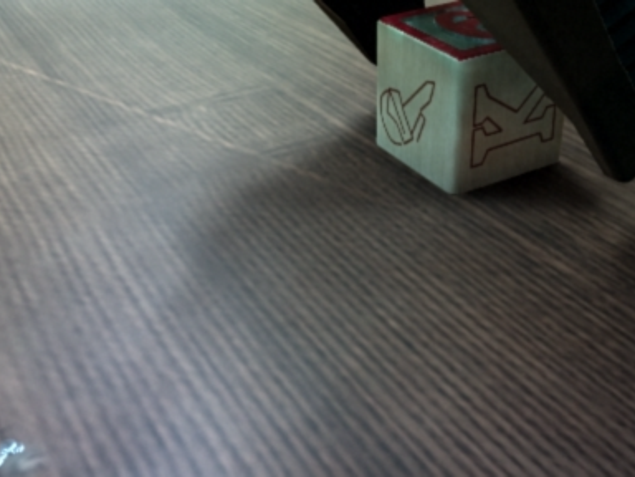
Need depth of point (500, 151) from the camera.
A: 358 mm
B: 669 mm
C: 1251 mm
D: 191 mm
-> D
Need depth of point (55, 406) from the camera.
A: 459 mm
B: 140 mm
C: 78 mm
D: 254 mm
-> B
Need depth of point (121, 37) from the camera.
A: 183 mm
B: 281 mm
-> B
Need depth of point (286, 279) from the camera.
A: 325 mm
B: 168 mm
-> B
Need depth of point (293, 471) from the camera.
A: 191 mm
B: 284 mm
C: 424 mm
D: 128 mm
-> D
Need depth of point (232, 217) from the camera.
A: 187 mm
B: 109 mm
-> A
